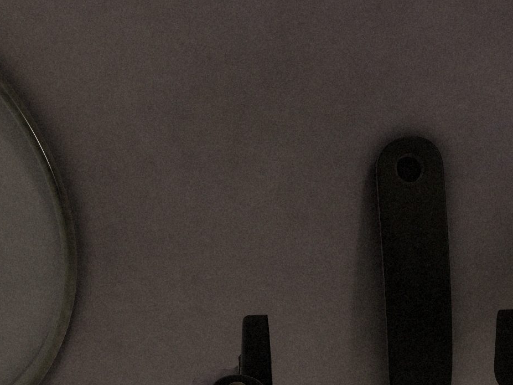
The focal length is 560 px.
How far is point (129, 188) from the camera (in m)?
0.24
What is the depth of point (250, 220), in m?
0.24
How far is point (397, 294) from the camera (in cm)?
22.7
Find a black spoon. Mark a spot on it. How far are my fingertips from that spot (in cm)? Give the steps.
Where the fingertips would meet: at (376, 334), depth: about 16.5 cm
Black spoon: at (420, 258), depth: about 22.4 cm
Forward = object depth - fingertip depth = 22.4 - 16.5 = 5.9 cm
Right of the fingertips: about 3.2 cm
Down from the fingertips: about -1.7 cm
Distance = sqrt(forward^2 + right^2 + down^2) = sqrt(5.9^2 + 3.2^2 + (-1.7)^2) = 6.9 cm
